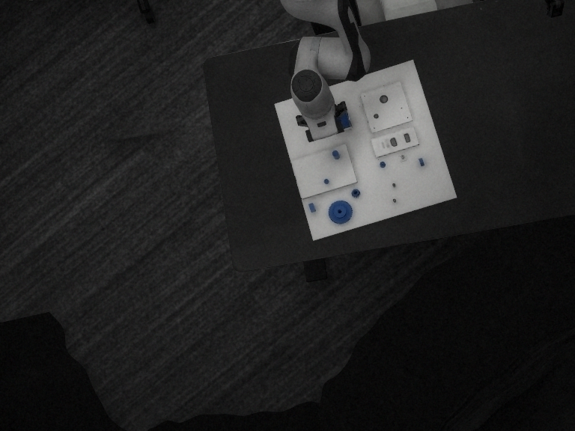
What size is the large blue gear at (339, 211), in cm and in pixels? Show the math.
Physical size ≈ 6.2 cm
Edge pixels: (331, 220), (348, 203)
Size in pixels = √((348 - 331)² + (220 - 203)²) = 24 px
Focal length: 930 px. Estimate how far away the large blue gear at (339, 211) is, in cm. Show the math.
Depth = focal length · physical size / size in pixels = 930 · 6.2 / 24 = 240.2 cm
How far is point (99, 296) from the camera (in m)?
3.262
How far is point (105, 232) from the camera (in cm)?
329.4
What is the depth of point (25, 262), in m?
3.327
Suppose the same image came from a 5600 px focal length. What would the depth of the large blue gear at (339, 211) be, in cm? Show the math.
Depth = focal length · physical size / size in pixels = 5600 · 6.2 / 24 = 1446.7 cm
